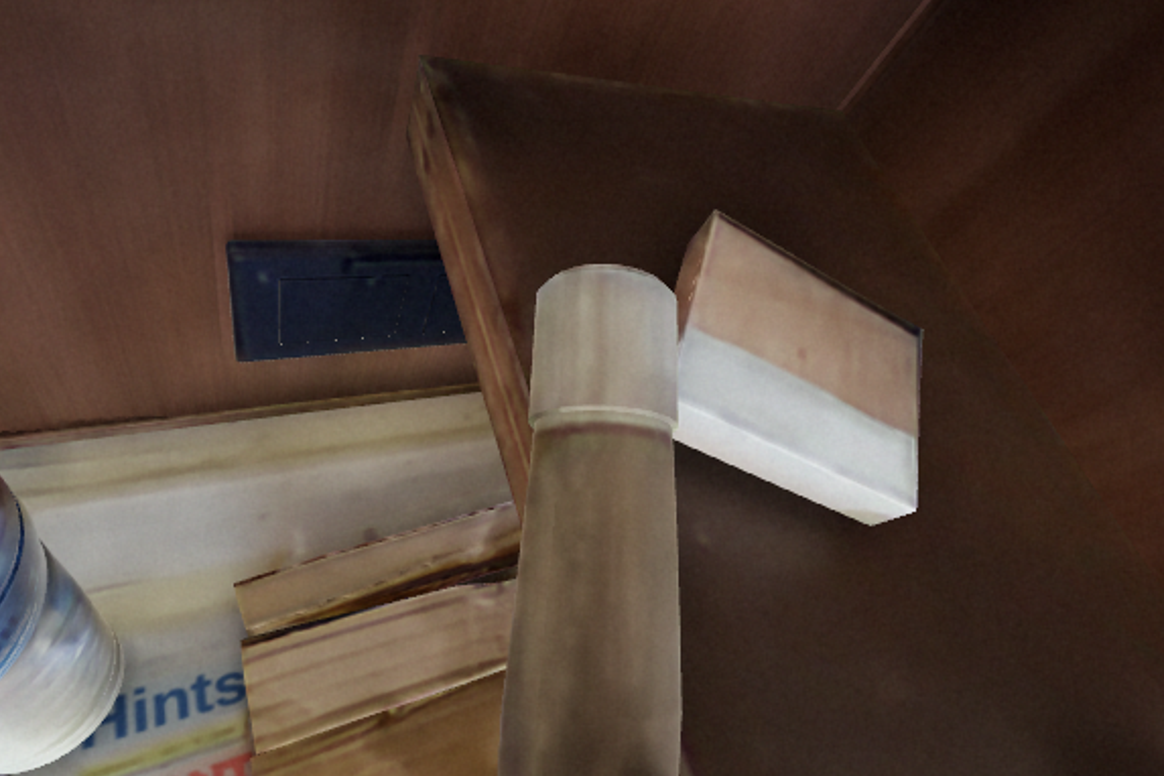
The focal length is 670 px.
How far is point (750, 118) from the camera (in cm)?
27.7
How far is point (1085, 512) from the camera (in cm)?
23.0
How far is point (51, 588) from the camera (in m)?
0.206
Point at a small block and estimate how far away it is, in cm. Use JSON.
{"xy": [833, 372], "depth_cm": 17.2}
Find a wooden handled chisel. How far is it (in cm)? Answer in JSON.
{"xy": [624, 665], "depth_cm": 8.7}
